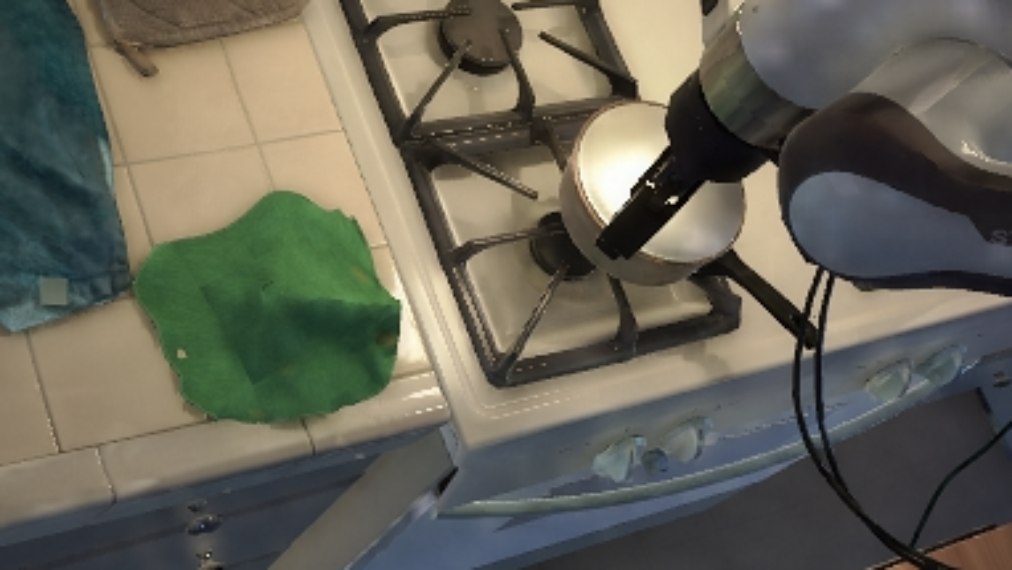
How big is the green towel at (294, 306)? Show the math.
Real size: about 18.5 cm
Endpoints: (169, 365), (375, 269)
Size in pixels = sqrt((375 - 169)^2 + (365 - 269)^2) = 227 px
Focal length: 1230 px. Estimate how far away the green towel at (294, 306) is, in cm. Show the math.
Depth = focal length * real size / size in pixels = 1230 * 18.5 / 227 = 100.2 cm
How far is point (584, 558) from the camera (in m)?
2.020
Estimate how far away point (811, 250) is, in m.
0.636
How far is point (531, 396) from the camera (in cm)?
102.5
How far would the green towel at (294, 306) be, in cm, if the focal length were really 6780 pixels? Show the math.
Depth = focal length * real size / size in pixels = 6780 * 18.5 / 227 = 552.6 cm
